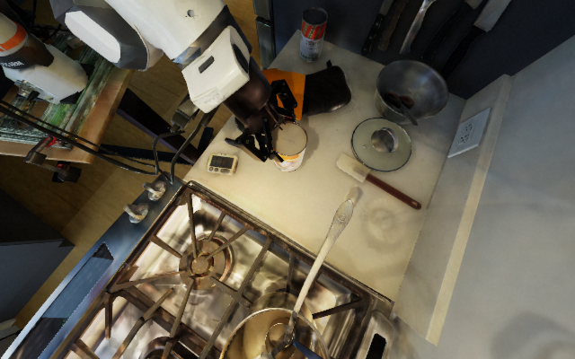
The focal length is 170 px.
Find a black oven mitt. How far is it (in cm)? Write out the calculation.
Location: (327, 93)
Edge pixels: (314, 72), (328, 113)
Span in the image = sqrt((328 - 314)**2 + (113 - 72)**2) = 43 px
Physical span ~ 13.6 cm
Depth = focal length * physical span / span in the image = 170 * 13.6 / 43 = 53.8 cm
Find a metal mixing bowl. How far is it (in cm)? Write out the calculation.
Location: (420, 78)
Edge pixels: (375, 91), (448, 91)
Span in the image = 448 - 375 = 73 px
Physical span ~ 20.2 cm
Depth = focal length * physical span / span in the image = 170 * 20.2 / 73 = 47.0 cm
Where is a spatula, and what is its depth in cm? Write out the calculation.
Location: (359, 170)
Edge pixels: (338, 158), (420, 208)
Span in the image = sqrt((420 - 338)**2 + (208 - 158)**2) = 96 px
Physical span ~ 25.1 cm
Depth = focal length * physical span / span in the image = 170 * 25.1 / 96 = 44.4 cm
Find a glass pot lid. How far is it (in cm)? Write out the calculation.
Location: (377, 155)
Edge pixels: (350, 144), (411, 144)
Span in the image = 411 - 350 = 61 px
Physical span ~ 17.6 cm
Depth = focal length * physical span / span in the image = 170 * 17.6 / 61 = 49.0 cm
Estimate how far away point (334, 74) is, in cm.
52.0
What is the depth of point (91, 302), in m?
0.37
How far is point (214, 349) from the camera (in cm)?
36.3
